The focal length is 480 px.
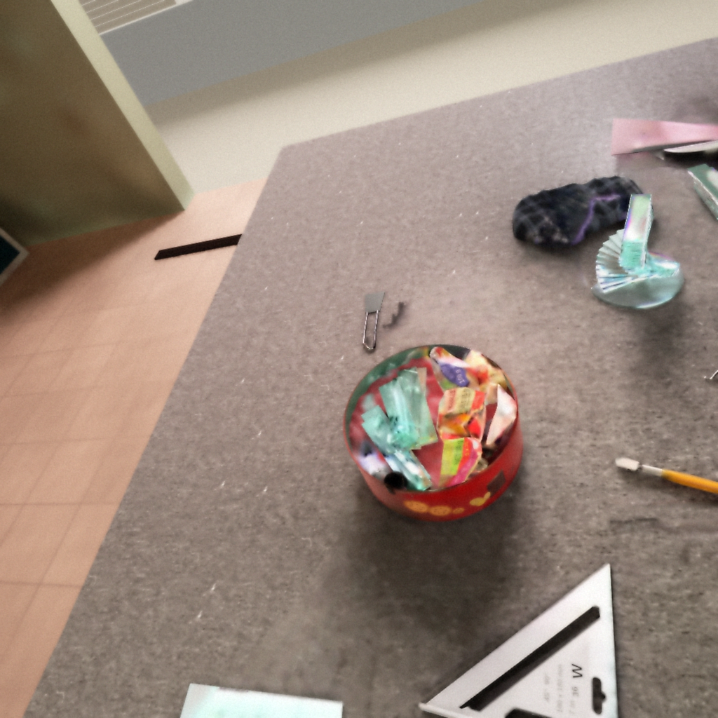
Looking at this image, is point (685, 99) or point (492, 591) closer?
point (492, 591)

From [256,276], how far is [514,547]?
0.82 meters

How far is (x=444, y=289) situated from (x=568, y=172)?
414mm

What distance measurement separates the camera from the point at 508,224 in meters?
0.99

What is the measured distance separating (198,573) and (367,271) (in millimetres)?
646

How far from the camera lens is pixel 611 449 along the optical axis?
63.4cm

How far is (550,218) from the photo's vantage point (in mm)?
918

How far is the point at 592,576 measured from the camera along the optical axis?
0.54m

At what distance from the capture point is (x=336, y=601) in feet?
2.01

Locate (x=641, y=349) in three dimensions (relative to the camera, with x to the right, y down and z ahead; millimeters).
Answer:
(417, -14, 716)

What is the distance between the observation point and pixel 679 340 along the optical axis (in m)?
0.71

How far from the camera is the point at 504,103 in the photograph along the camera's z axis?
4.390 ft

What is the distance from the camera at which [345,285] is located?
1023 mm

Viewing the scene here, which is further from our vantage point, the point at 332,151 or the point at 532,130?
the point at 332,151

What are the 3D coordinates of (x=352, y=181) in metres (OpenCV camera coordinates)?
(-0.018, -0.477, 1.305)

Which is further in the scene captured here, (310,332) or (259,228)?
(259,228)

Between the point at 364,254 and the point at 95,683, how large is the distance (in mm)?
866
